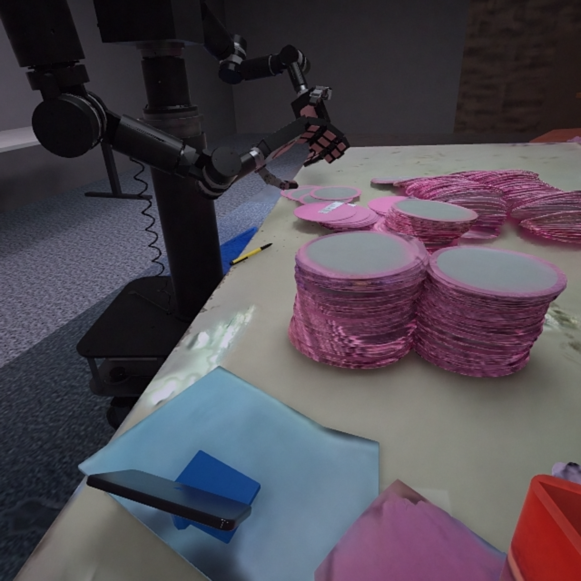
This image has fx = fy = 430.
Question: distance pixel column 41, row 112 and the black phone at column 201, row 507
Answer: roughly 69.0 centimetres

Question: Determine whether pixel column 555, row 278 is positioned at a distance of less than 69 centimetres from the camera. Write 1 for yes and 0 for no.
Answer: 1

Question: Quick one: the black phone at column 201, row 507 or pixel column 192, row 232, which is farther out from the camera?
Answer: pixel column 192, row 232

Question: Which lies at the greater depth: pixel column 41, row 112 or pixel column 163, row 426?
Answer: pixel column 41, row 112

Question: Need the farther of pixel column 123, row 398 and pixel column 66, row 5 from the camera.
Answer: pixel column 123, row 398

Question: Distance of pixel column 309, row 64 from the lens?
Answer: roughly 162.7 centimetres

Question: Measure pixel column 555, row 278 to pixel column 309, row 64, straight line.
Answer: roughly 140.7 centimetres

